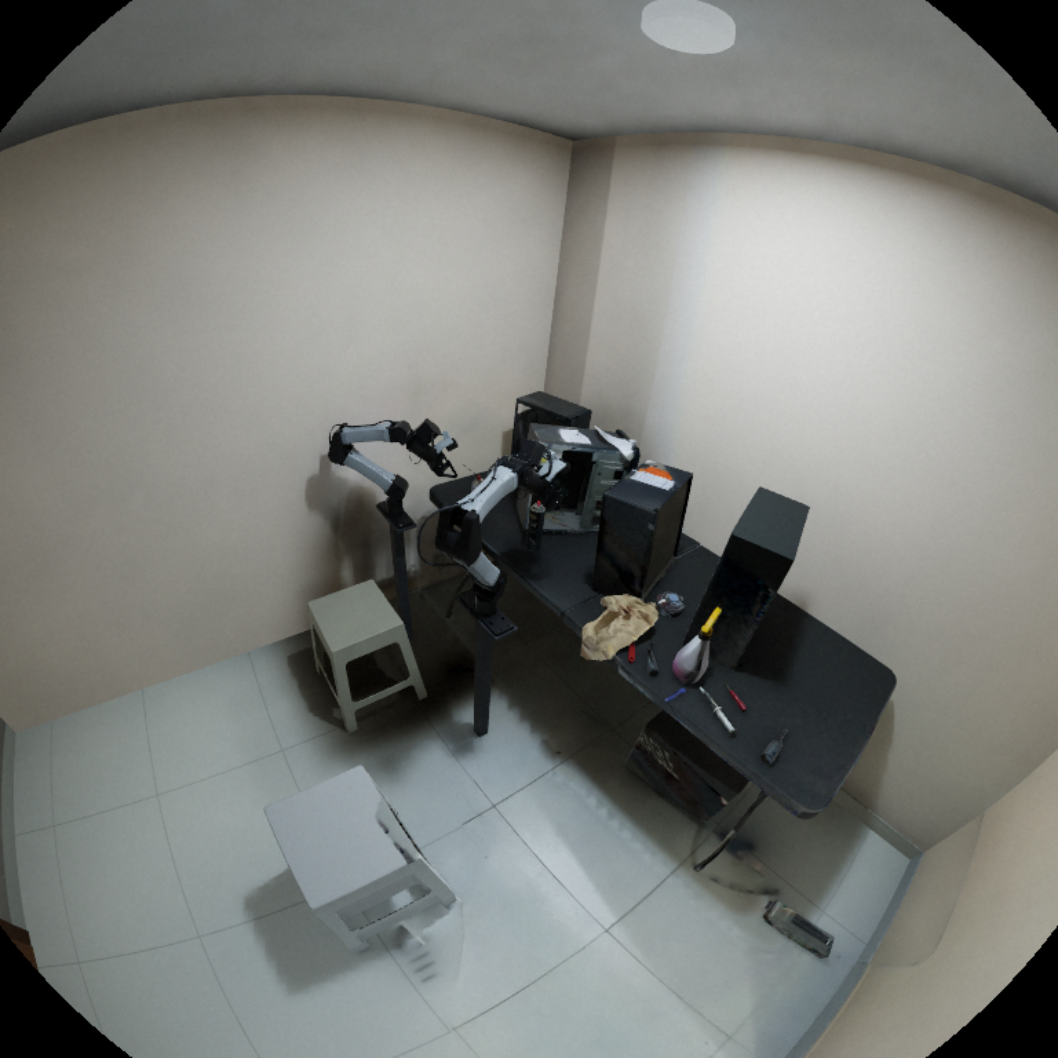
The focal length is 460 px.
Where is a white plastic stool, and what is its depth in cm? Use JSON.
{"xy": [321, 820], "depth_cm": 84.0}
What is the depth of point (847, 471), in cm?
119.8
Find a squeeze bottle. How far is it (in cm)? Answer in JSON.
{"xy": [688, 668], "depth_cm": 109.3}
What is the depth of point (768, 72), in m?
0.56
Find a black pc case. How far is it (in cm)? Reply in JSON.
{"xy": [630, 542], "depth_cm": 127.3}
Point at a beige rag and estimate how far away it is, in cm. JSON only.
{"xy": [634, 619], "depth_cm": 124.5}
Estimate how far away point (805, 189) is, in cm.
95.8
